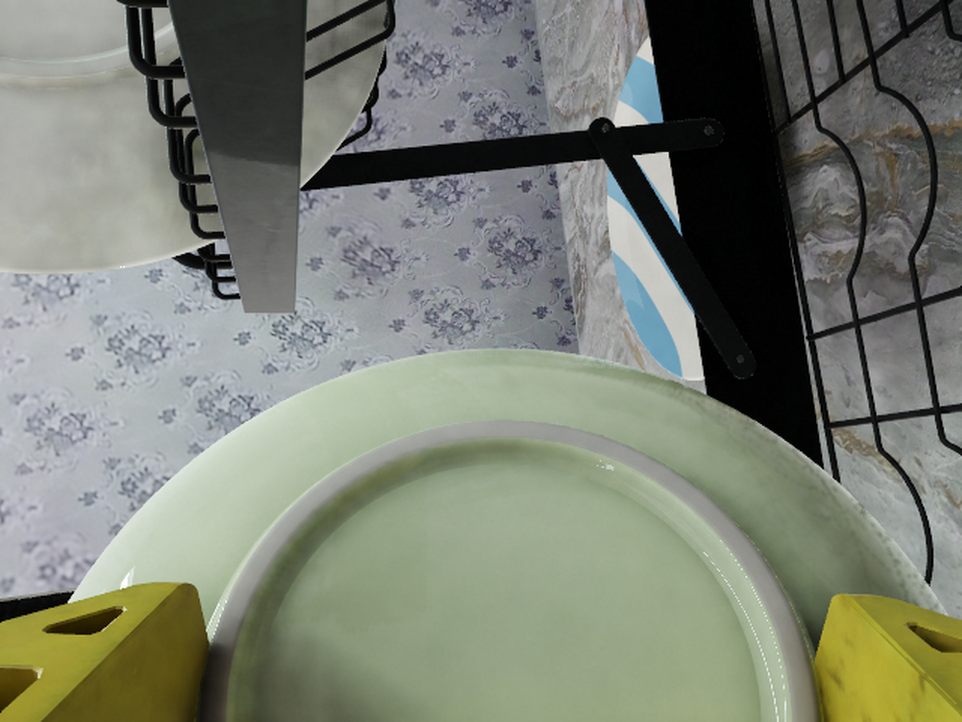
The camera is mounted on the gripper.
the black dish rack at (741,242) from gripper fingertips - 291 millimeters.
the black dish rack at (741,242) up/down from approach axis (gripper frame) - 63 millimeters down.
